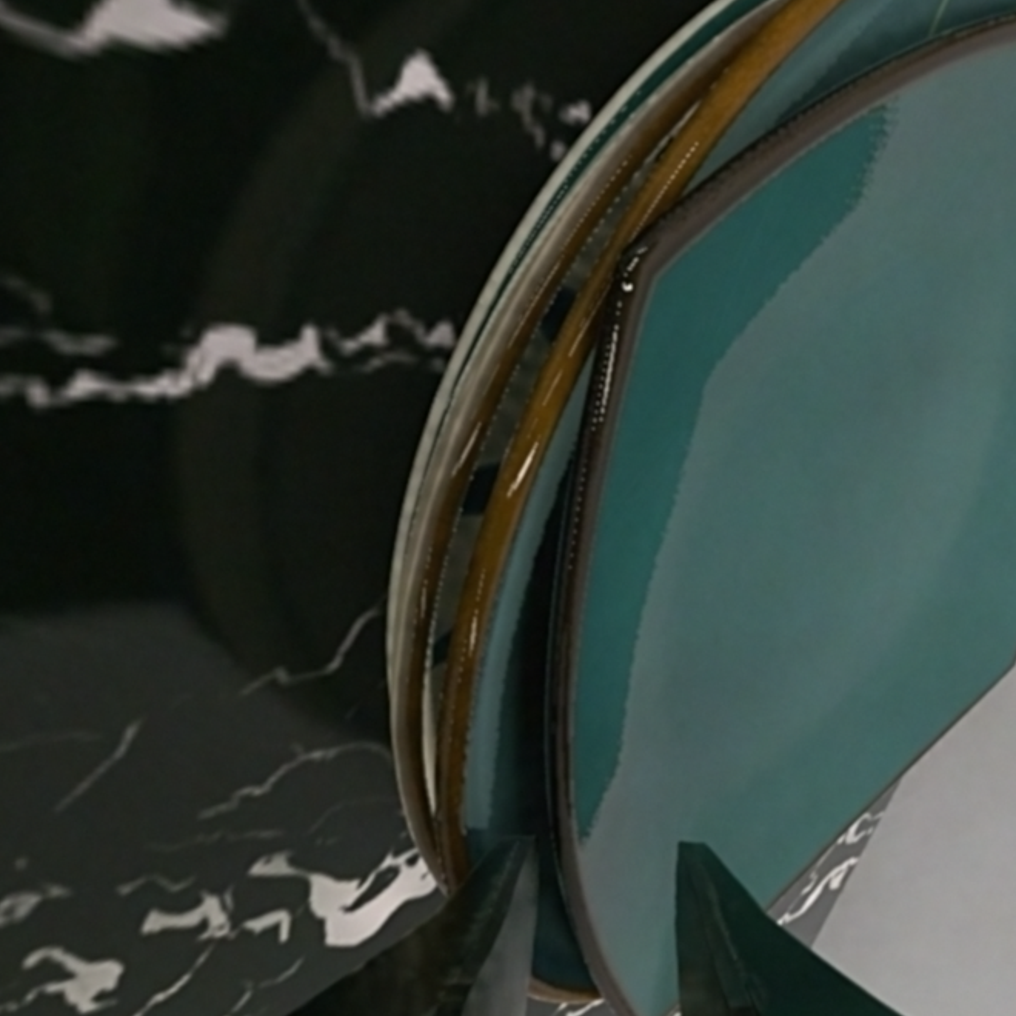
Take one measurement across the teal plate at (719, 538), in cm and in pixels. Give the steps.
True size ~ 17.4 cm
Edge pixels: (613, 1012), (979, 20)
Apparent size = sqrt((979 - 613)**2 + (1012 - 20)**2) = 1057 px
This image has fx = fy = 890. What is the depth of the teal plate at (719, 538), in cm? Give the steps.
Depth = focal length * true size / apparent size = 890 * 17.4 / 1057 = 14.7 cm
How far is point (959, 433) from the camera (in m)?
0.21
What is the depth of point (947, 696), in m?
0.27
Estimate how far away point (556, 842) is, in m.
0.14
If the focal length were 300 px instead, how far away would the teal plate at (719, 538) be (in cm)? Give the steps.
Depth = focal length * true size / apparent size = 300 * 17.4 / 1057 = 4.9 cm
